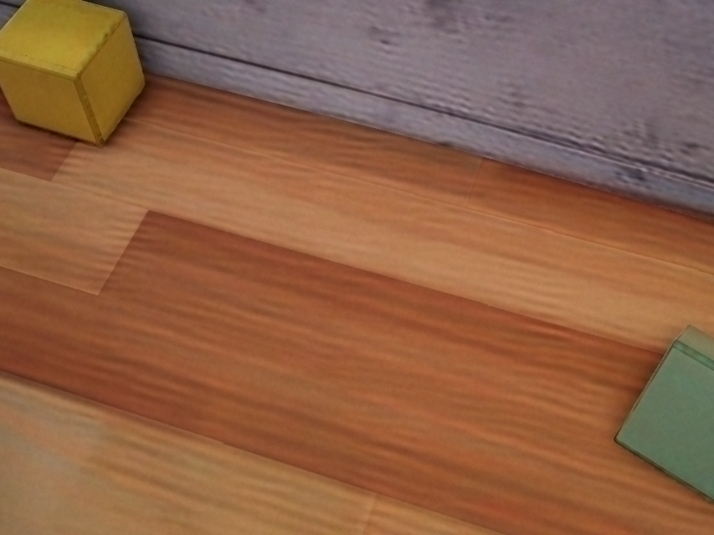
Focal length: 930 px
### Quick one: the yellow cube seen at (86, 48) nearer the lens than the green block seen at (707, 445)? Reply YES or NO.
NO

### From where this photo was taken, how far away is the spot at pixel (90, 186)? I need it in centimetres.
26.7 centimeters or so.

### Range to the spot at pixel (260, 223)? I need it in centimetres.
The spot at pixel (260, 223) sits about 25.9 centimeters away.

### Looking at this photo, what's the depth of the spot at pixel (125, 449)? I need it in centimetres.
About 22.2 centimeters.

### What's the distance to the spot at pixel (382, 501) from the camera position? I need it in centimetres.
Maybe 21.3 centimeters.

